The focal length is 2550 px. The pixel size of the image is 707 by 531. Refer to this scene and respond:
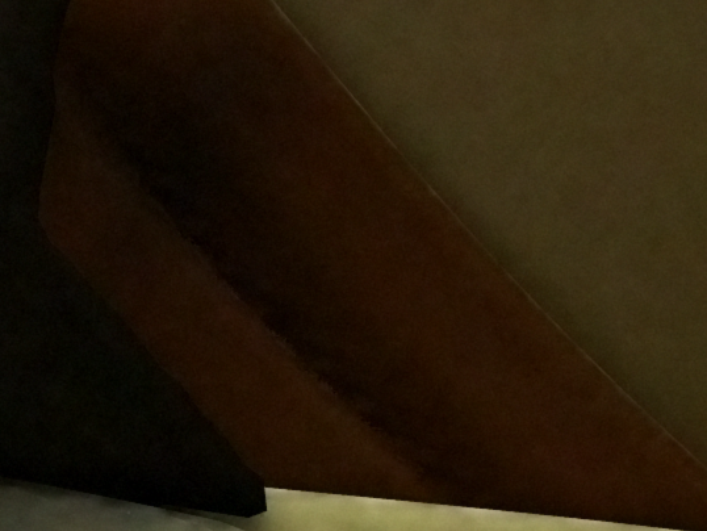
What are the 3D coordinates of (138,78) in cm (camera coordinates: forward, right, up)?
(51.1, -4.3, 3.7)

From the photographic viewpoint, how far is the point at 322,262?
20.01 inches

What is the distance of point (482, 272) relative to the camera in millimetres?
507

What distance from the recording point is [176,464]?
44.0cm

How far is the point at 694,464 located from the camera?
49.6 centimetres

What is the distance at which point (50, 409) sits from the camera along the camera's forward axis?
0.44 metres

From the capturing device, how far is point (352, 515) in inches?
17.81

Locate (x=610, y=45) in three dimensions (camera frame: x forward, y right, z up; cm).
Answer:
(53.4, 5.3, 4.6)

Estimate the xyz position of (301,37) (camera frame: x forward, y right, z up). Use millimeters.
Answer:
(508, -10, 45)

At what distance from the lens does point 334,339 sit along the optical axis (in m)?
0.51

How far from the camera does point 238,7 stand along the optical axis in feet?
1.66

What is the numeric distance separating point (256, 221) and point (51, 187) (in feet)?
0.14

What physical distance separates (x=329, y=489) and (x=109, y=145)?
0.268ft

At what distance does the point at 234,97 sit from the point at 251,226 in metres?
0.03

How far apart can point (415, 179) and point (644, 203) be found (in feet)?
0.17

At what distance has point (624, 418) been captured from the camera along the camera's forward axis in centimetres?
49.9

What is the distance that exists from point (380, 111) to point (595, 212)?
49 mm
